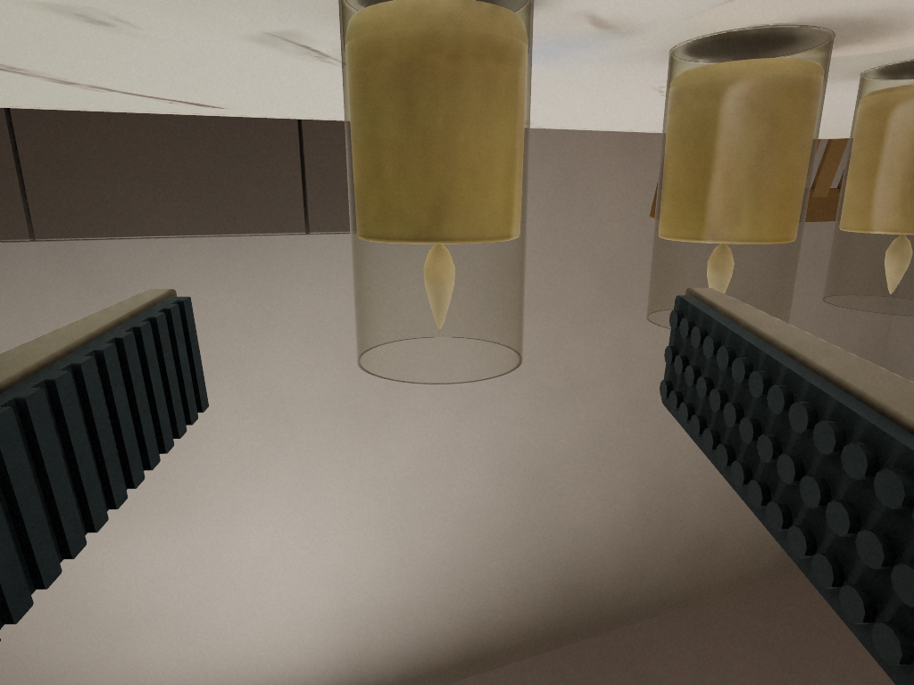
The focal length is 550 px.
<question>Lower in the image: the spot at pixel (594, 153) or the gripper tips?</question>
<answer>the gripper tips</answer>
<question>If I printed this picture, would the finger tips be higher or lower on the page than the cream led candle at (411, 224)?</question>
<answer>lower</answer>
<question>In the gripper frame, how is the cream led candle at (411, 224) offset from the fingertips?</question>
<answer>6 millimetres to the left, 13 millimetres up, 44 millimetres forward</answer>
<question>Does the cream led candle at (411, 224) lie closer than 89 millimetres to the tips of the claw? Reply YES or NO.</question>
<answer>YES</answer>
